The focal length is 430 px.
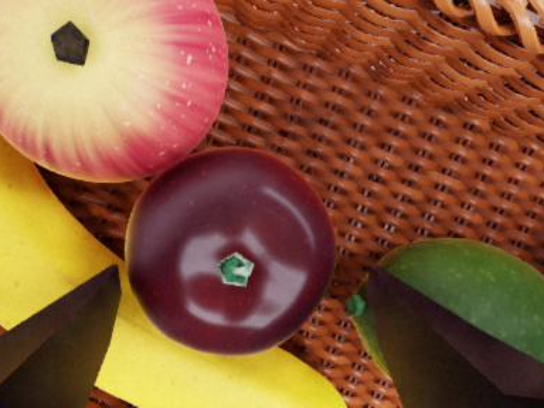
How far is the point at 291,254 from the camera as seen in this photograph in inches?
4.67

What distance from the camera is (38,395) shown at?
8.3 cm

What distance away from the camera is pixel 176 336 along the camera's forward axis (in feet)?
0.386

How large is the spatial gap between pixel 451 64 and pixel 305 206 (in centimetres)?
7.5

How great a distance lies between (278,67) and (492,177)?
99 millimetres

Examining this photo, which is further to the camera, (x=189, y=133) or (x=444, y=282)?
(x=444, y=282)

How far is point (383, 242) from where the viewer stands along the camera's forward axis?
0.185 meters

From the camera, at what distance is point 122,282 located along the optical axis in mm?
150

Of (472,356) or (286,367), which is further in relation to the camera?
(286,367)

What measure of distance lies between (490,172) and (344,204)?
0.199 feet

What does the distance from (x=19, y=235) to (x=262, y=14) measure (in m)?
0.110

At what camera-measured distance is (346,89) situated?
0.171 meters

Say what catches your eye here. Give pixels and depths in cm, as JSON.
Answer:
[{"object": "dark purple fruit", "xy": [196, 228], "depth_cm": 11.3}]

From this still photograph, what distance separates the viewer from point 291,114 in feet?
0.560

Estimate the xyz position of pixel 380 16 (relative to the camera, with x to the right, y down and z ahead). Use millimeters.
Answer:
(33, -58, 135)

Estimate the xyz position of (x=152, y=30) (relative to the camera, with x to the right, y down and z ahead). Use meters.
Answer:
(-0.027, -0.039, 0.096)

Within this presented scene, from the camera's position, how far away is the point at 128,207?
0.174 metres
